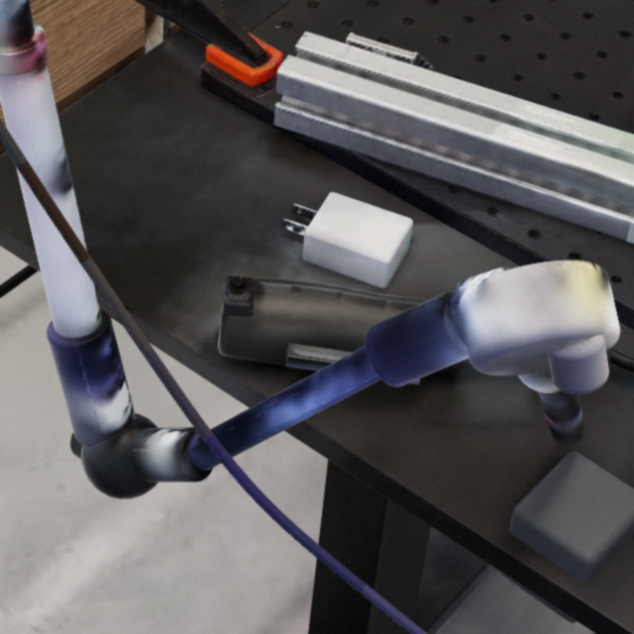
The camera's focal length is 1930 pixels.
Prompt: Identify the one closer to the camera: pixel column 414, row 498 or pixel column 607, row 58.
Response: Pixel column 414, row 498 is in front.

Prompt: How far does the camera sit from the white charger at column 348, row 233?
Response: 98.3 centimetres from the camera.

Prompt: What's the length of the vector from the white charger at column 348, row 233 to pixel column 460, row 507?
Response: I'd say 16.6 centimetres.

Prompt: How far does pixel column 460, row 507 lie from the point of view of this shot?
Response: It's 89.3 centimetres away.

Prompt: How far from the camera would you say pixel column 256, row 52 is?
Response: Maybe 106.8 centimetres.

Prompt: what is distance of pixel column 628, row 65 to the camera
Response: About 110.7 centimetres.

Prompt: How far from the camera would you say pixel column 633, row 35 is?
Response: It's 112.7 centimetres away.

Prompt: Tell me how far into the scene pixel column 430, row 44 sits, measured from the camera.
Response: The camera is 110.8 centimetres from pixel column 430, row 44.

